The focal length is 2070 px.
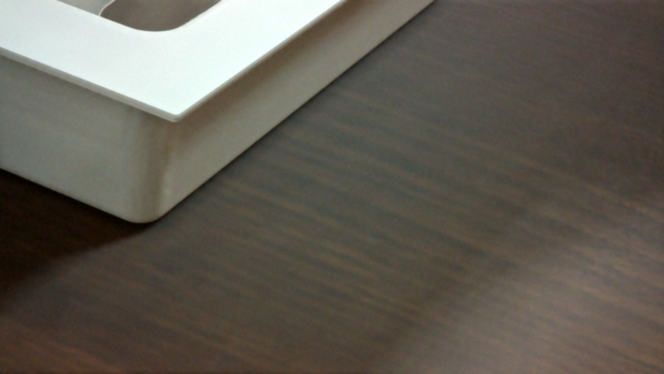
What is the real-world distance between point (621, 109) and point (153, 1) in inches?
4.04

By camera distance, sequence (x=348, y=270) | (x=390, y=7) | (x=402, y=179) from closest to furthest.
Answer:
(x=348, y=270), (x=402, y=179), (x=390, y=7)

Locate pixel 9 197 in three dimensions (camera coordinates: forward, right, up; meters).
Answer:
(0.400, -0.062, -0.002)

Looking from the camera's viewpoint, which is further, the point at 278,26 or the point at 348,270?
the point at 348,270

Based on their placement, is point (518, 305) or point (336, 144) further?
point (336, 144)

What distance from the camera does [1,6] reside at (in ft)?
1.175

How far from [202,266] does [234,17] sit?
0.166ft

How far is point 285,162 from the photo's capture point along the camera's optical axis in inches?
16.37

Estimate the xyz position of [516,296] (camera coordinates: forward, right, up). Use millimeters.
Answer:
(383, 34, -20)

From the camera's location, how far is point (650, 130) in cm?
43.5

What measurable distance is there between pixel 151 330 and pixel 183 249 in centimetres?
2.6

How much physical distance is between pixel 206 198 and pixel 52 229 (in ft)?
0.103

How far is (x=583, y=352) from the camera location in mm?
370

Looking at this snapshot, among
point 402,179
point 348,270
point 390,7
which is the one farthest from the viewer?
point 390,7

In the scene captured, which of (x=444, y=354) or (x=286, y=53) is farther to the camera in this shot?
(x=286, y=53)

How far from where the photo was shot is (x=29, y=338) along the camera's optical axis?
36.4cm

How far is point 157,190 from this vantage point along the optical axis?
0.385 m

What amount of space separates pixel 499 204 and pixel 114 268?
7.8 centimetres

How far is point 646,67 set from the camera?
17.98 inches

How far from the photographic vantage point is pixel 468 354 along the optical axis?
1.205 feet

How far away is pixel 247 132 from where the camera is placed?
0.409 m

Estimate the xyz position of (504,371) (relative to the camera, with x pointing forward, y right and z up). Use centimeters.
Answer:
(36.4, 3.0, -3.2)
